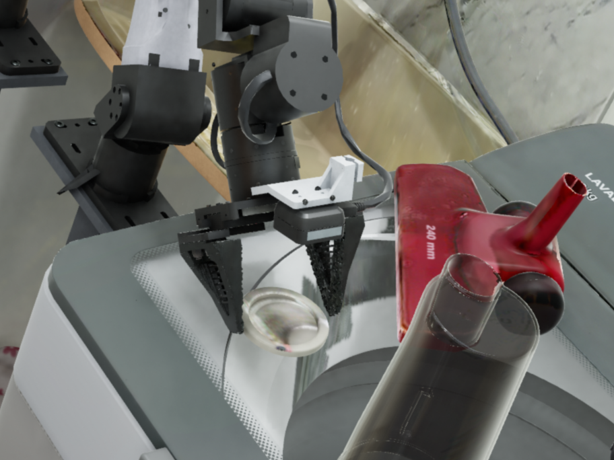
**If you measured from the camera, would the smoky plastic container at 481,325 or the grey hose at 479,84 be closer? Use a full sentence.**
The nearer to the camera, of the smoky plastic container at 481,325 and the grey hose at 479,84, is the smoky plastic container.

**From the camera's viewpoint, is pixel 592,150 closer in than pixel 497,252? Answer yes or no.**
no

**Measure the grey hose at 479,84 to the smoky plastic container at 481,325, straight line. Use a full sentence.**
A string stretched from the grey hose at 479,84 to the smoky plastic container at 481,325 would measure 2.7 ft.

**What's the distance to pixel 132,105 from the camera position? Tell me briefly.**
The z-distance from the camera to pixel 132,105 is 4.0 ft.

